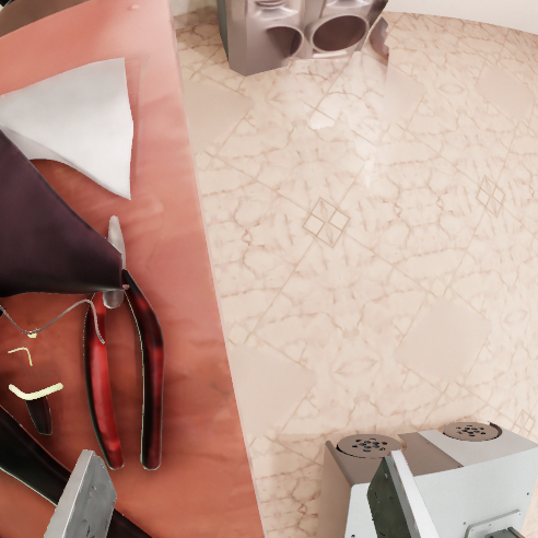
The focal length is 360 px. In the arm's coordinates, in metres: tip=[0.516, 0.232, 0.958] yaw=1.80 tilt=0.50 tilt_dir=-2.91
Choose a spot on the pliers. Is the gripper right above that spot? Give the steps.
Pliers: at (153, 363)
Where the gripper would land: (242, 324)
Offset right in the picture: about -0.045 m
Offset up in the picture: about 0.026 m (as if seen from straight overhead; perspective puts the point's pixel below the landing spot)
Picture right, in the arm's axes = (cos(yaw), sin(yaw)) = (cos(1.80), sin(1.80)) = (-0.227, 0.974)
Picture up, in the arm's axes = (-sin(yaw), cos(yaw)) = (-0.974, -0.227)
Move = offset right * picture right + offset up * picture up = -0.045 * (-0.227, 0.974) + 0.026 * (-0.974, -0.227) = (-0.015, -0.050) m
New position = tip + move = (0.516, 0.232) + (-0.015, -0.050) = (0.501, 0.182) m
Length of the move = sqrt((-0.015)^2 + (-0.050)^2) = 0.052 m
Lined up (within 0.02 m)? 0.052 >= 0.02, so no
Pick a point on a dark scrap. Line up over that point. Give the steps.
Dark scrap: at (75, 129)
Where the gripper would land: (242, 324)
Offset right in the picture: about -0.099 m
Offset up in the picture: about 0.162 m
Picture right, in the arm's axes = (cos(yaw), sin(yaw)) = (cos(1.80), sin(1.80)) = (-0.227, 0.974)
Picture up, in the arm's axes = (-sin(yaw), cos(yaw)) = (-0.974, -0.227)
Move = offset right * picture right + offset up * picture up = -0.099 * (-0.227, 0.974) + 0.162 * (-0.974, -0.227) = (-0.135, -0.133) m
New position = tip + move = (0.516, 0.232) + (-0.135, -0.133) = (0.381, 0.099) m
Length of the move = sqrt((-0.135)^2 + (-0.133)^2) = 0.190 m
Lined up before moving (within 0.02 m)? 0.190 >= 0.02, so no
